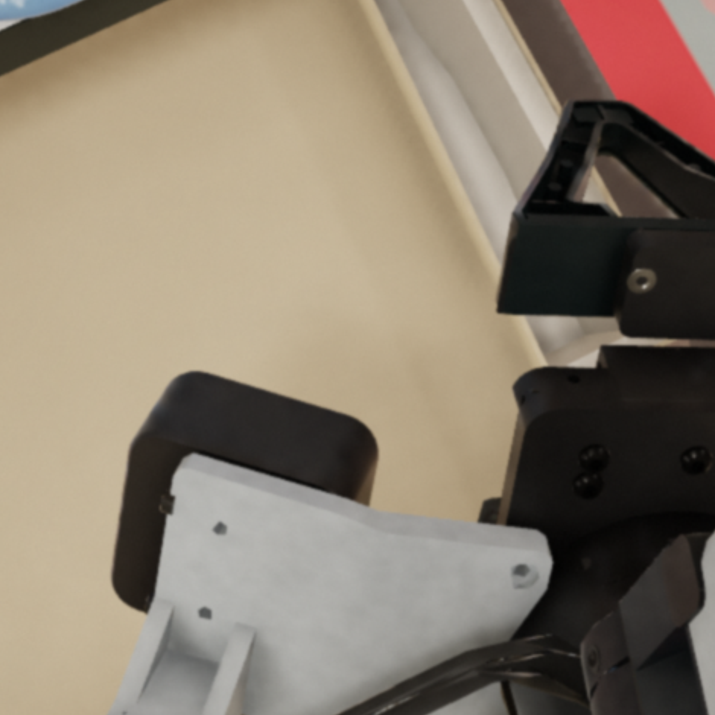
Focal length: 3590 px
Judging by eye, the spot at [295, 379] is 97 cm from the camera.
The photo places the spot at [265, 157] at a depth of 100 cm.
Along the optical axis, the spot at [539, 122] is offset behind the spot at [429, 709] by 39 cm.
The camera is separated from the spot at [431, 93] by 102 cm.
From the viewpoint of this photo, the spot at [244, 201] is 100 cm away.
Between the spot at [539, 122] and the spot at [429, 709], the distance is 41 cm.
